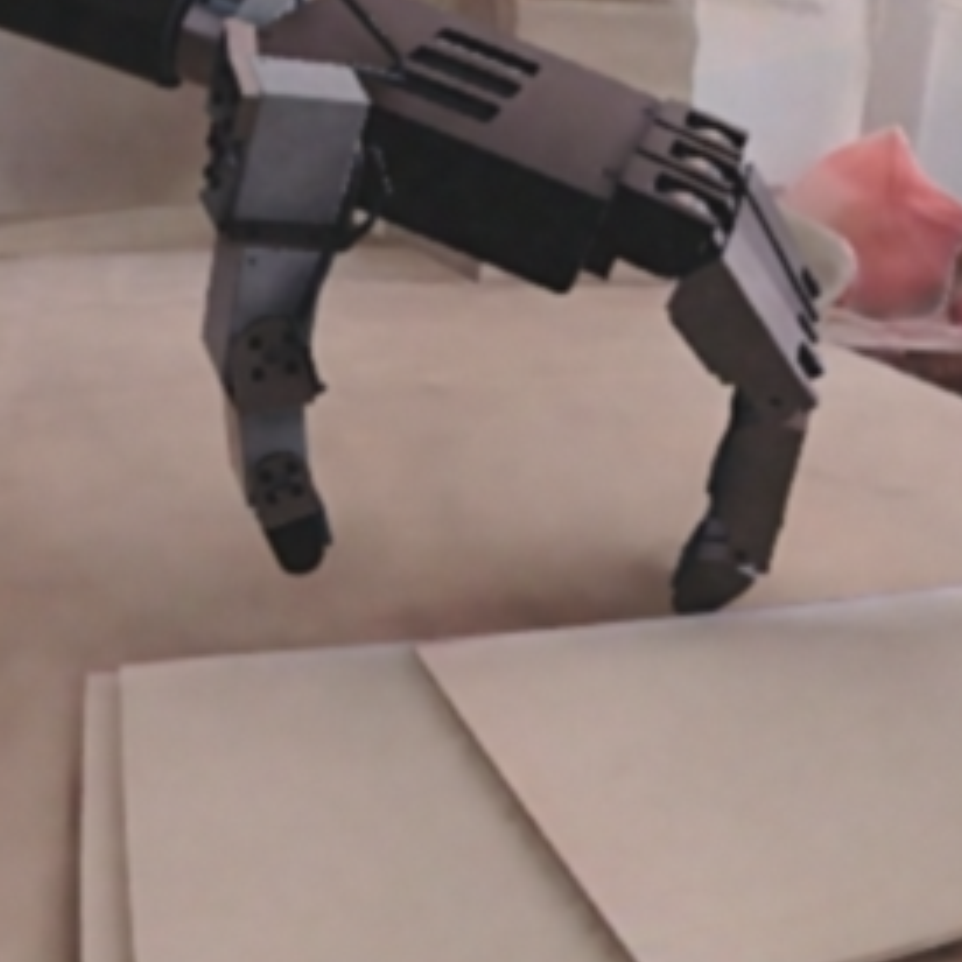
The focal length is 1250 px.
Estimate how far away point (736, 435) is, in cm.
37.9
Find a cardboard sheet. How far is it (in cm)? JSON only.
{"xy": [764, 795], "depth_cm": 30.9}
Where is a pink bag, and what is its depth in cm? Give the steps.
Pixel: (897, 236)
Opposite edges: (819, 160), (947, 299)
Size in the image = √((947 − 819)² + (299 − 160)²) = 189 px
True size ≈ 30.8 cm
Distance = focal length × true size / size in the image = 1250 × 30.8 / 189 = 203.7 cm
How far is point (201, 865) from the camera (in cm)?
26.6
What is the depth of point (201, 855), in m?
0.269
